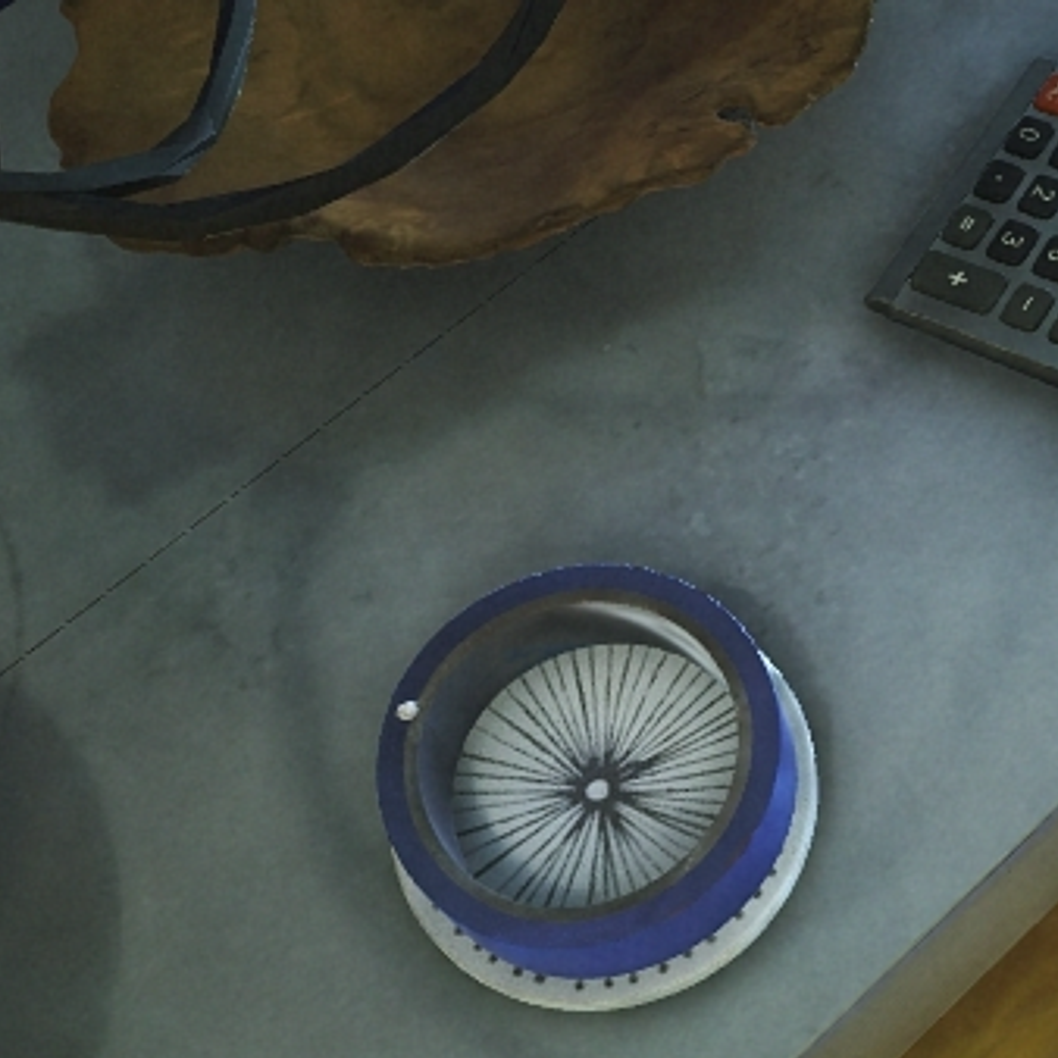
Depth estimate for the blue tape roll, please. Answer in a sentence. The blue tape roll sits 40.3 centimetres from the camera.
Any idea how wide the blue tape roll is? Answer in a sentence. From the image, the width of the blue tape roll is estimated at 9.2 centimetres.
